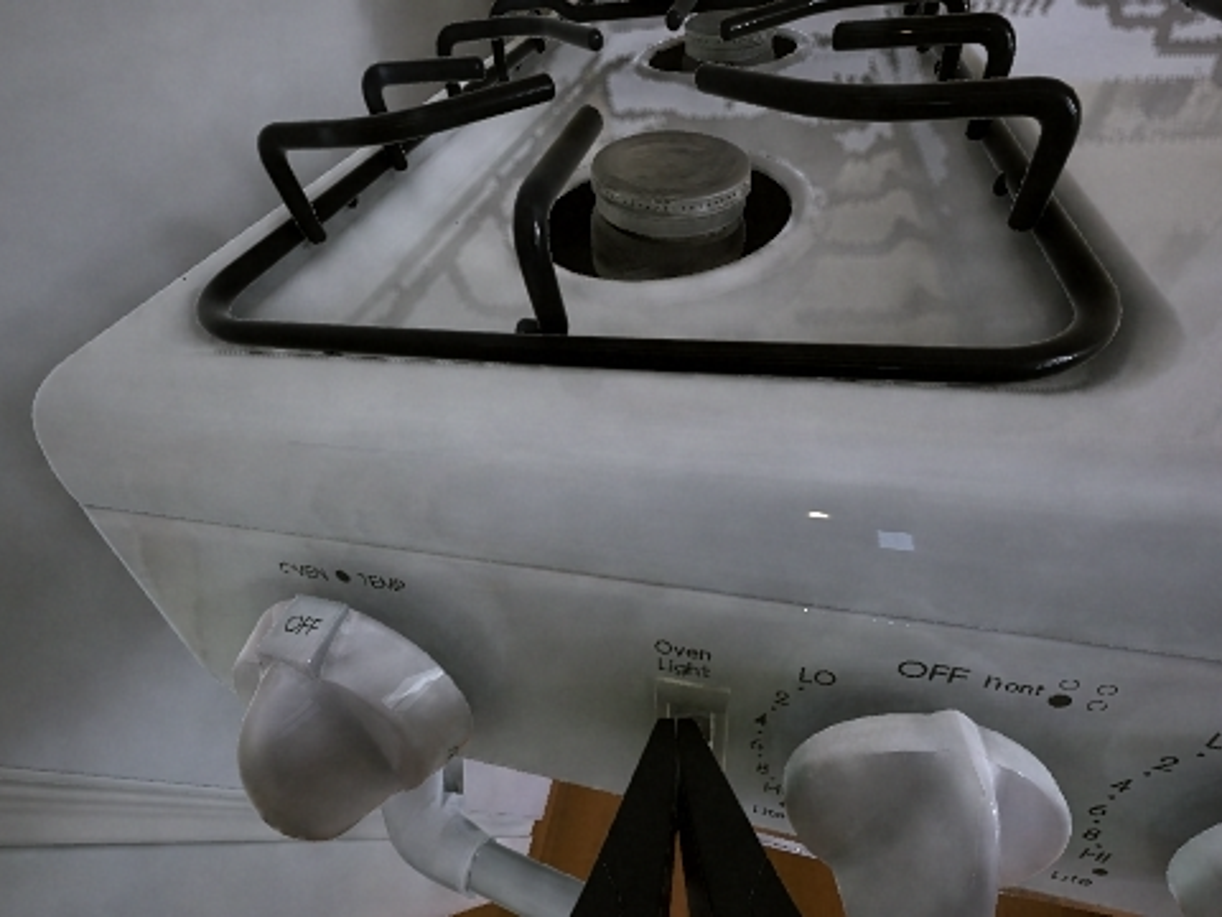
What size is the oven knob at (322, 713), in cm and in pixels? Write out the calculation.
Real span ≈ 5.2 cm
Endpoints: (248, 639), (399, 790)
Apparent span = √((399 - 248)² + (790 - 639)²) = 214 px
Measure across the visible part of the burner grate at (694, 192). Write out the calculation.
Real span ≈ 21.9 cm
Endpoints: (277, 192), (1053, 192)
Apparent span = 1053 - 277 = 776 px
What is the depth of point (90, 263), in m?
0.193
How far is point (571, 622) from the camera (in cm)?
10.6
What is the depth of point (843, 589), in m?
0.086
